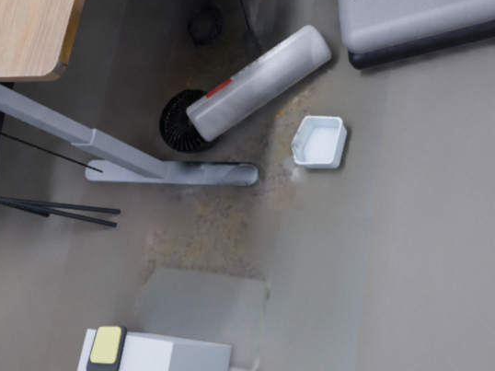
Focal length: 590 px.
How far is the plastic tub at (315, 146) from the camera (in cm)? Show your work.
Physical span ~ 14.3 cm
Opposite edges: (291, 142), (345, 142)
Apparent span = 345 - 291 = 54 px
Depth = focal length * physical span / apparent span = 590 * 14.3 / 54 = 156.2 cm
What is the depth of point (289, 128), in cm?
172.5
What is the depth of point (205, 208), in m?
1.791
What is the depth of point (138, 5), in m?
2.209
